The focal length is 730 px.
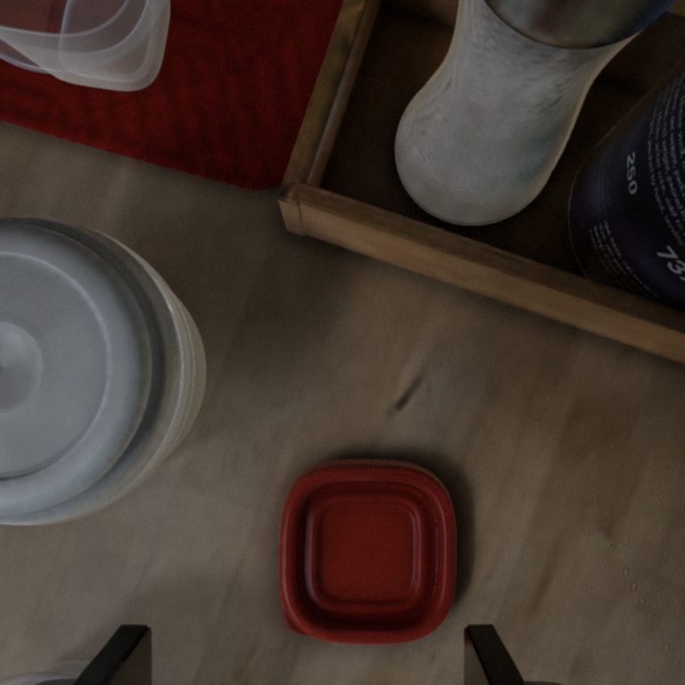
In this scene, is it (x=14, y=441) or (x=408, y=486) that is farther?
(x=408, y=486)

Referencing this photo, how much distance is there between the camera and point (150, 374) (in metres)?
0.207

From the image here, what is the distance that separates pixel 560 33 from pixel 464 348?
15.8 centimetres

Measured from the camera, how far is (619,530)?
282 mm

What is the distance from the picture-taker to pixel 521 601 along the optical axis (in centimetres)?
28.1

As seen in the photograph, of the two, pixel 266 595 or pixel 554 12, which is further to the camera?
pixel 266 595

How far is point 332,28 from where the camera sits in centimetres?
28.9

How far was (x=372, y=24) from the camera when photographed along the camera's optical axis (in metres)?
0.277

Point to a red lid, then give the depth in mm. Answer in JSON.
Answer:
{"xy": [383, 557], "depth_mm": 276}

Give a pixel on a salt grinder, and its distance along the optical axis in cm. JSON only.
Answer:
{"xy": [476, 159], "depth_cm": 22.0}

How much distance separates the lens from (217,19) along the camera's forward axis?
28.9 cm

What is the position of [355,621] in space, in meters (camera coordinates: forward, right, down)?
(0.274, 0.005, 0.105)

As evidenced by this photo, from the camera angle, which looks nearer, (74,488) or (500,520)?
(74,488)

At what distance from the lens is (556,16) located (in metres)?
0.135

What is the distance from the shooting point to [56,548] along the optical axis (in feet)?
0.923

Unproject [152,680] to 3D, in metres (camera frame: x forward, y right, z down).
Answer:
(0.279, -0.073, 0.130)

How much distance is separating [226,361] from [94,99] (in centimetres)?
11.6

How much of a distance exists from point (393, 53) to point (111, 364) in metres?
0.166

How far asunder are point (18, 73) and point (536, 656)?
1.000 ft
